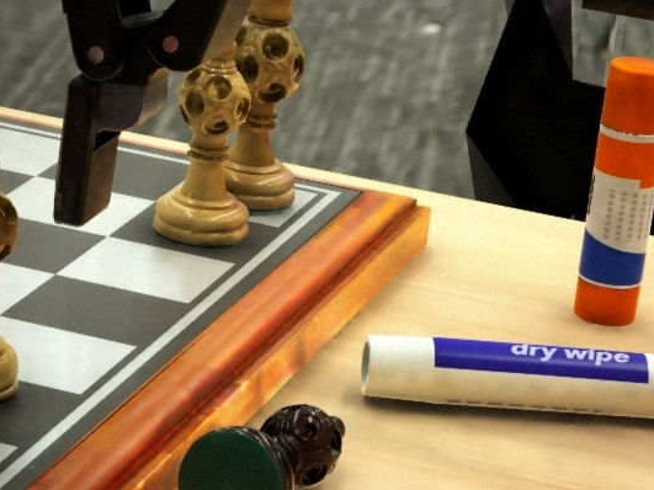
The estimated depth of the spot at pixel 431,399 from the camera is 79.0 centimetres.
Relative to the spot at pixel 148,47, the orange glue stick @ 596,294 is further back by 20.2 centimetres.
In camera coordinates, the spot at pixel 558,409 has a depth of 79.5 centimetres.
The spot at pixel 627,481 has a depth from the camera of 75.9 centimetres.
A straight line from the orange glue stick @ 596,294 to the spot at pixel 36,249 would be 17.4 centimetres long.
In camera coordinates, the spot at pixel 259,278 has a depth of 81.7 centimetres.
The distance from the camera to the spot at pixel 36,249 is 81.9 centimetres.
